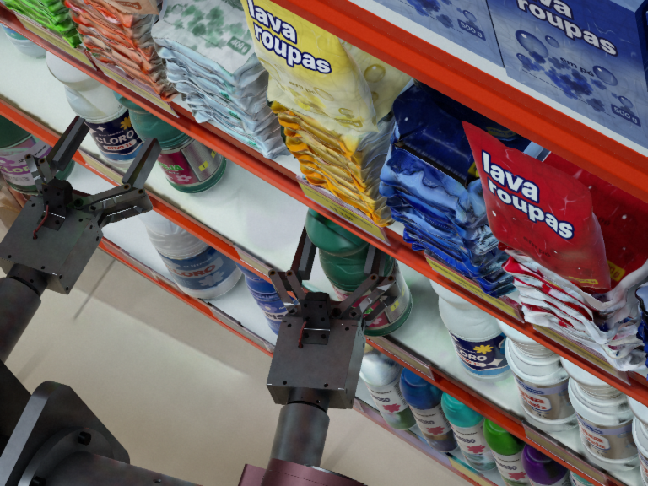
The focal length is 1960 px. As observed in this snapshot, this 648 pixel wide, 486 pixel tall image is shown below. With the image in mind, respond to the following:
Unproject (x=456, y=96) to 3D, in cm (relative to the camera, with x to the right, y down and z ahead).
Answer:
(10.0, -11.0, 147.6)

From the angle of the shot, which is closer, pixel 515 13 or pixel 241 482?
pixel 515 13

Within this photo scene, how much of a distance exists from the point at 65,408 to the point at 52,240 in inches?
21.94

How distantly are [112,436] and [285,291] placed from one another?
0.445 meters

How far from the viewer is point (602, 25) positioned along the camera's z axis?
123.9 centimetres

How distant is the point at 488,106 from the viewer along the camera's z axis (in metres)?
1.453

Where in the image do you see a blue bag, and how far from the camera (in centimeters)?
(427, 194), 170.2 centimeters

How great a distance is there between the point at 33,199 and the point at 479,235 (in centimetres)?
60.5

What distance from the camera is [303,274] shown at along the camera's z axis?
2039mm

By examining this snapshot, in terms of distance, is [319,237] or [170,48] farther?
[319,237]

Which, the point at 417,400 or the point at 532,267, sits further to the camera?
the point at 417,400

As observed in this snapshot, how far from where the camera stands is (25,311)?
2.037 m

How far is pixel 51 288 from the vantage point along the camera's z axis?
207.5cm

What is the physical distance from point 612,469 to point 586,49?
85.5 centimetres

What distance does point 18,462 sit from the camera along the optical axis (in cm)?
148.7

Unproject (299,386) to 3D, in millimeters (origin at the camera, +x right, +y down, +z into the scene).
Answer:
(-24, 143, 1941)

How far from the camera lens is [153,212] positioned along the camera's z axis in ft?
8.332

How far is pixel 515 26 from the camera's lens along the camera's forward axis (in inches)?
52.10
